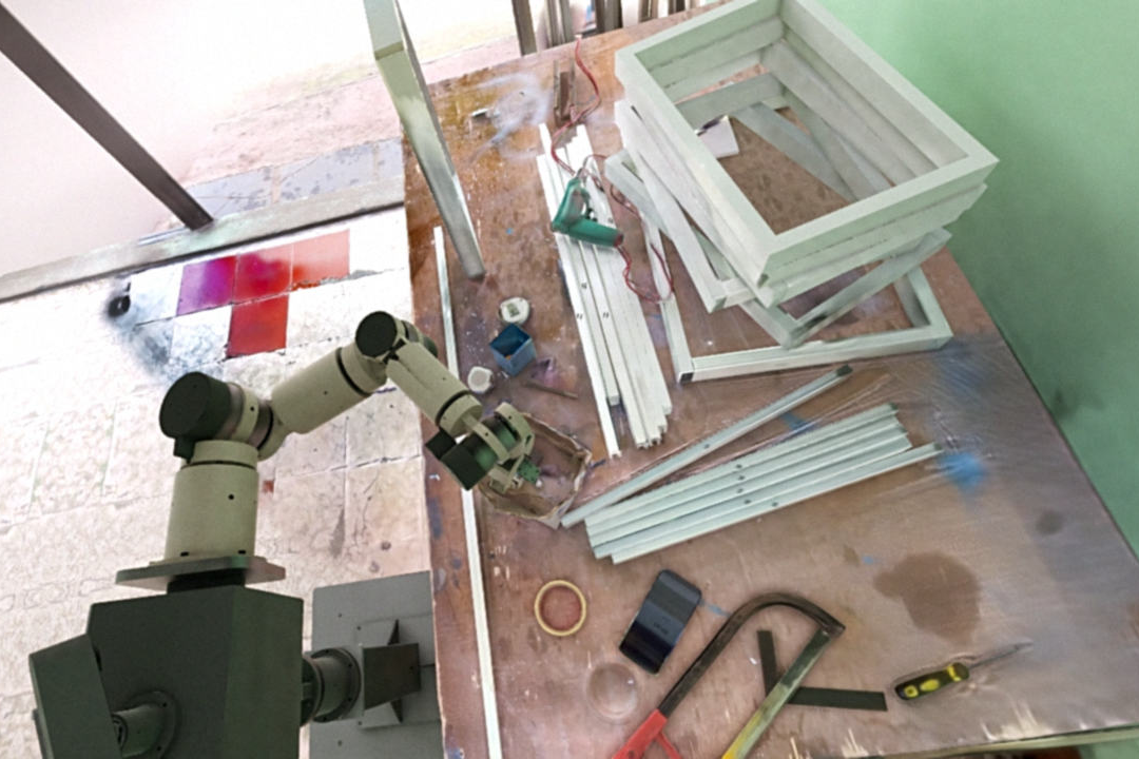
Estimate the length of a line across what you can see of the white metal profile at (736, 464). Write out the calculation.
Physical span ≈ 60.2 cm
Edge pixels: (584, 521), (896, 406)
Span in the image = √((896 − 584)² + (521 − 406)²) = 333 px
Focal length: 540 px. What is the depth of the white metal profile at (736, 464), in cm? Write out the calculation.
Distance = focal length × physical span ÷ span in the image = 540 × 60.2 ÷ 333 = 97.6 cm
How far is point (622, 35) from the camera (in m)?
1.58
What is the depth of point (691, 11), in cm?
156.3
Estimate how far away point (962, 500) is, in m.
0.93
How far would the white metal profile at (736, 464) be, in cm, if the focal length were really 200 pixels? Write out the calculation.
Distance = focal length × physical span ÷ span in the image = 200 × 60.2 ÷ 333 = 36.2 cm
